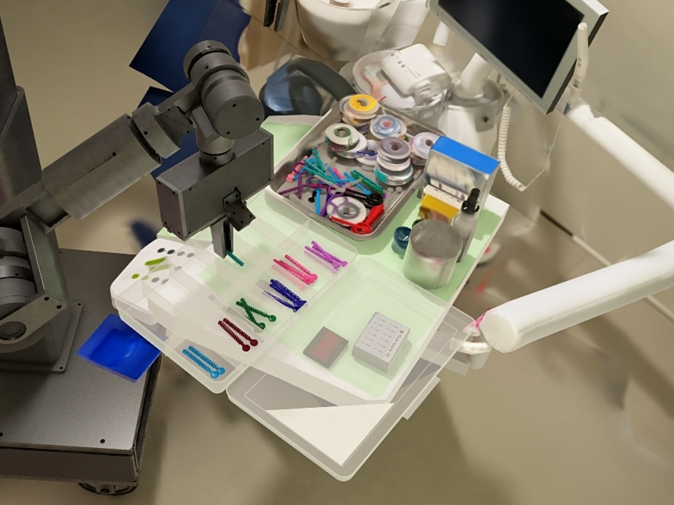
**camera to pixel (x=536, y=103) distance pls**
1.57 metres

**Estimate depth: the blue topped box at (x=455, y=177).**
1.22 metres

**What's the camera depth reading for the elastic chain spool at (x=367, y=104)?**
1.35 metres

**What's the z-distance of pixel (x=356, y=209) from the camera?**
1.23 metres

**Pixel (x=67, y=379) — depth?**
1.69 metres

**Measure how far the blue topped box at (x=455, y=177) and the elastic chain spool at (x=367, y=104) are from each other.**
0.23 metres

